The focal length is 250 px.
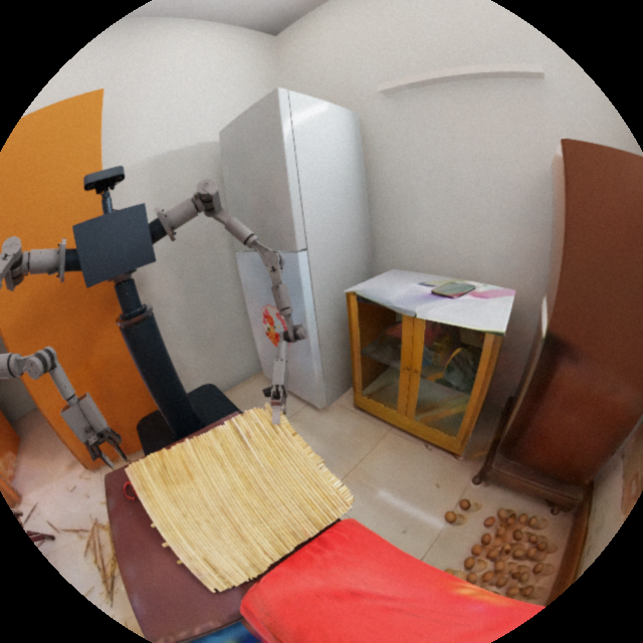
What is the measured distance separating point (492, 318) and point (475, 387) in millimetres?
262

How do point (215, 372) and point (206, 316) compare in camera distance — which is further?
point (215, 372)

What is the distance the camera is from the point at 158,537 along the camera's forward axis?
0.375 m

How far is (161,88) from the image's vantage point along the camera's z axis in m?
0.766

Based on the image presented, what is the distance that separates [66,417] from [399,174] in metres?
1.608

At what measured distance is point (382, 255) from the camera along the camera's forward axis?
1393 millimetres

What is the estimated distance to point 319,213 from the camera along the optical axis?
1.038 meters

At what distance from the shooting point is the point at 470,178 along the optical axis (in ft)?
2.856

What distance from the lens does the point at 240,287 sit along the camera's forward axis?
155.9 cm

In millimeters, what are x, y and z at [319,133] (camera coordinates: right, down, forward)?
(-7, -855, 914)

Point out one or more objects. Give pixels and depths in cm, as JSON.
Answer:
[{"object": "yellow framed cabinet door", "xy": [380, 341], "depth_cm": 104.8}, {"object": "phone", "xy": [457, 288], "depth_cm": 93.0}, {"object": "freezer door", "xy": [268, 127], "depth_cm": 81.0}, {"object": "yellow straw mat", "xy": [250, 500], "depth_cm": 47.8}]

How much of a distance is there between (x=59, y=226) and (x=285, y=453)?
1.330 meters

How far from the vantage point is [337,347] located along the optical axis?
1.342 m

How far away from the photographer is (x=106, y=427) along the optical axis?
1.387ft

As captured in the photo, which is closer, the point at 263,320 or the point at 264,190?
the point at 264,190

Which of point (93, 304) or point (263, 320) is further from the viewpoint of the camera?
point (263, 320)

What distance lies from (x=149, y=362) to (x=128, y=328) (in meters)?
0.152

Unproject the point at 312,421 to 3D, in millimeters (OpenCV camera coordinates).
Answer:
(-48, 558, 1323)
